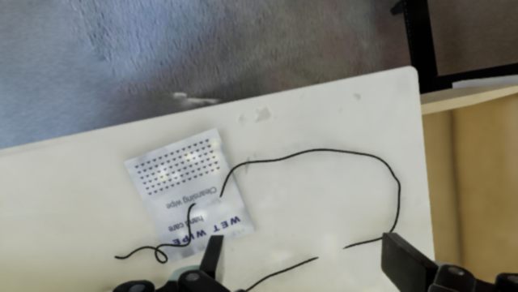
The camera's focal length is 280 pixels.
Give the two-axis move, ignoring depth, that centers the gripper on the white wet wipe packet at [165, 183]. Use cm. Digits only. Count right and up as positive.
[-8.7, 2.5]
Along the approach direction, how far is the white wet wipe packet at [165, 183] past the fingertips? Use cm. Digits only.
3.5
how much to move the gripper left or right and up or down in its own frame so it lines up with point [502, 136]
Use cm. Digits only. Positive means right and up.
[26.7, 4.5]
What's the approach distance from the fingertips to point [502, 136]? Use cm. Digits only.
16.4
